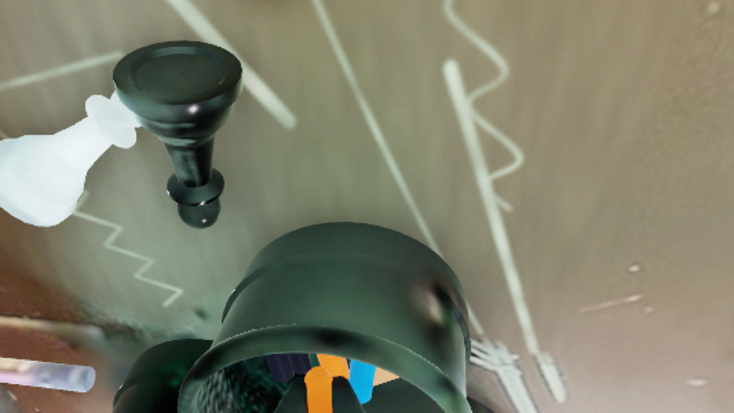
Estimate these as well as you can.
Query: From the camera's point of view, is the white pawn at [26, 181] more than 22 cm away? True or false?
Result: false
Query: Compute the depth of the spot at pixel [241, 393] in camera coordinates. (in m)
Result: 0.13 m
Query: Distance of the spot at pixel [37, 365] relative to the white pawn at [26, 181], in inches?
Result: 3 in
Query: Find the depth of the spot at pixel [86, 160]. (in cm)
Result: 10 cm
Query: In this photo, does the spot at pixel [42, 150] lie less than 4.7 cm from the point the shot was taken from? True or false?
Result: false
